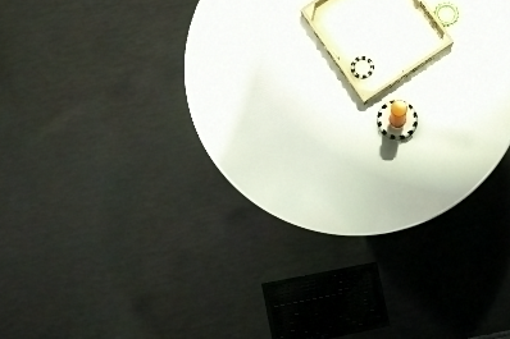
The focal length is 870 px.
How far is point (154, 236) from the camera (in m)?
3.26
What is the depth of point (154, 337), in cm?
318.6
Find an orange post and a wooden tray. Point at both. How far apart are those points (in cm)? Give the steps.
Orange post: at (397, 122), depth ≈ 213.7 cm
Wooden tray: at (390, 18), depth ≈ 229.2 cm
Gap across the image ≈ 26.8 cm
Depth gap = 229.2 - 213.7 = 15.5 cm
Straight-line distance = sqrt(gap across the image^2 + depth gap^2) = sqrt(26.8^2 + 15.5^2) = 31.0 cm
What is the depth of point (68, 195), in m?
3.30
